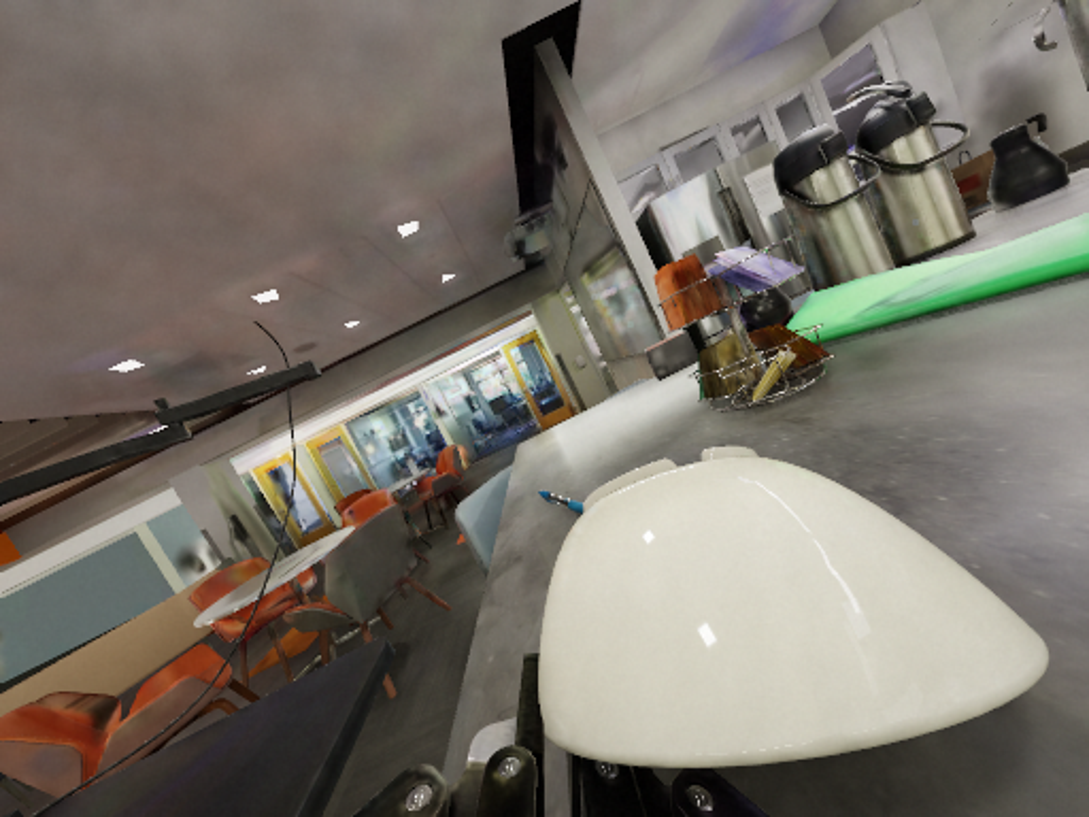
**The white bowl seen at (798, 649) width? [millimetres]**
About 65 millimetres

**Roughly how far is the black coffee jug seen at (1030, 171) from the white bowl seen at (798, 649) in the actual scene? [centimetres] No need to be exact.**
About 151 centimetres

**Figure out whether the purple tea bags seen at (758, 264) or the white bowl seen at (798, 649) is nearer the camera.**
The white bowl

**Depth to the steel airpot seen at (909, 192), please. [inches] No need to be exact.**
About 30 inches

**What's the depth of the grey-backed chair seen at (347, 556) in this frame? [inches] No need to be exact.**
About 67 inches

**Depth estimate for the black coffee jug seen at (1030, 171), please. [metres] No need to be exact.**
About 0.82 metres

